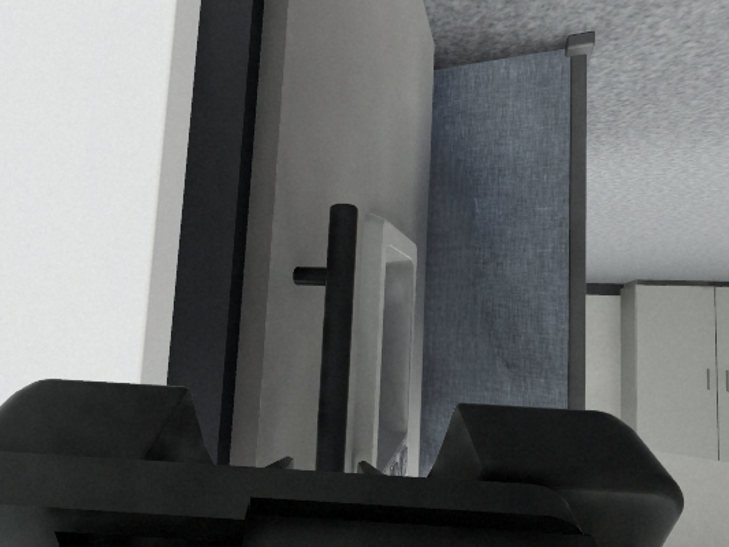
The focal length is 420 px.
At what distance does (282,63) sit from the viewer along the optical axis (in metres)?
0.166

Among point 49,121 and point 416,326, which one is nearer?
point 49,121

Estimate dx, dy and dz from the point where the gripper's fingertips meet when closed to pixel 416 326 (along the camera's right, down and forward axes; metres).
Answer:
(0.066, -0.016, 0.282)

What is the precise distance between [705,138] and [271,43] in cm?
93.1

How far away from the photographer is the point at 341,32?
22.2cm

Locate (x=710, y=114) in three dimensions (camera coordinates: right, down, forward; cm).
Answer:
(55.5, -25.7, 71.9)

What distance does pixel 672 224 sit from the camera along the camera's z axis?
1.489 m

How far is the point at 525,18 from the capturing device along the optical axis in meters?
0.500

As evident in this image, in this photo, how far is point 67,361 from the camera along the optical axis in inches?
4.76

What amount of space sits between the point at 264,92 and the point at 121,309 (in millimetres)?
100

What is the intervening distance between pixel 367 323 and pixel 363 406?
5.0cm

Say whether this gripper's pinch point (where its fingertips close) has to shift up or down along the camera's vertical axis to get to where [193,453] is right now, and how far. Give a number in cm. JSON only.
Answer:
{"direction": "up", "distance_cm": 4.8}

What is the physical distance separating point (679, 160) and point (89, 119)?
1.098 meters

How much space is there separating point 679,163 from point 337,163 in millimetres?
998

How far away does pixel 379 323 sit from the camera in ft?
0.858

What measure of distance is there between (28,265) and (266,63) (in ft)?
0.377

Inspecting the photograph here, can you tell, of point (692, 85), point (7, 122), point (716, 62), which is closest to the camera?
point (7, 122)

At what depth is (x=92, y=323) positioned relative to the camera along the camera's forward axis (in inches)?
5.06

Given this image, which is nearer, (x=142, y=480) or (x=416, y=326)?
(x=142, y=480)

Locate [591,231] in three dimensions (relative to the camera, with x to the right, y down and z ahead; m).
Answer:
(0.850, -0.158, 1.650)

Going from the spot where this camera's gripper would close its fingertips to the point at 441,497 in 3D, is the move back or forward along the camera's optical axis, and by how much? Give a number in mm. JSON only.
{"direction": "back", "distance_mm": 113}

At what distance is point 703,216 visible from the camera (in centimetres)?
136.6

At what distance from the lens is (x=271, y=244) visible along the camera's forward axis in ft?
0.522

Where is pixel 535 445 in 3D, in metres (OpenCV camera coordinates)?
(0.017, 0.018, 0.044)

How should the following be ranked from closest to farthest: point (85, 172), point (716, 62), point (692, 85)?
1. point (85, 172)
2. point (716, 62)
3. point (692, 85)

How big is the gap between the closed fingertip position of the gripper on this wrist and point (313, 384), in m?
0.053
